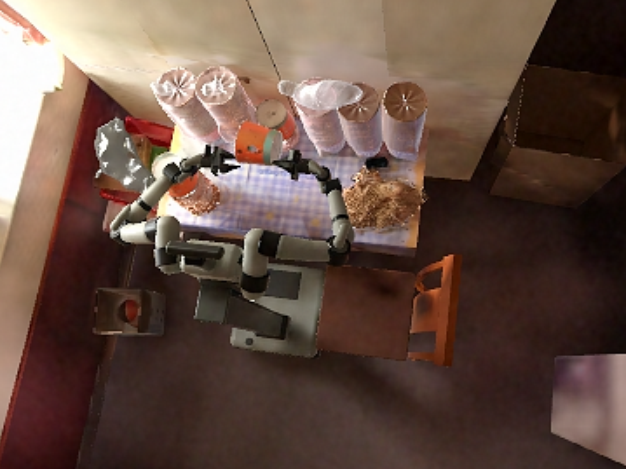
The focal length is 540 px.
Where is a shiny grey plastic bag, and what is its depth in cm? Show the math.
Position in the image: (119, 152)
Edges: (98, 129), (132, 189)
Size in pixels = sqrt((132 - 98)**2 + (189 - 129)**2) = 69 px
True size ~ 35.4 cm
Distance = focal length * true size / size in pixels = 540 * 35.4 / 69 = 277.0 cm
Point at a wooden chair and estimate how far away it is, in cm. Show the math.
Position in the image: (354, 297)
Edges: (383, 358), (391, 270)
Size in pixels = sqrt((391 - 383)**2 + (358 - 270)**2) = 88 px
True size ~ 42.8 cm
Distance = focal length * true size / size in pixels = 540 * 42.8 / 88 = 262.6 cm
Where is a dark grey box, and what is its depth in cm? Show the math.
Position in the image: (105, 316)
Edges: (96, 312), (165, 312)
Size in pixels = 165 - 96 = 69 px
True size ~ 36.8 cm
Distance = focal length * true size / size in pixels = 540 * 36.8 / 69 = 288.0 cm
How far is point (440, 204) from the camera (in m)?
3.165
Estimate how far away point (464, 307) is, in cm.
302.7
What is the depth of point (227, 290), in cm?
188.7
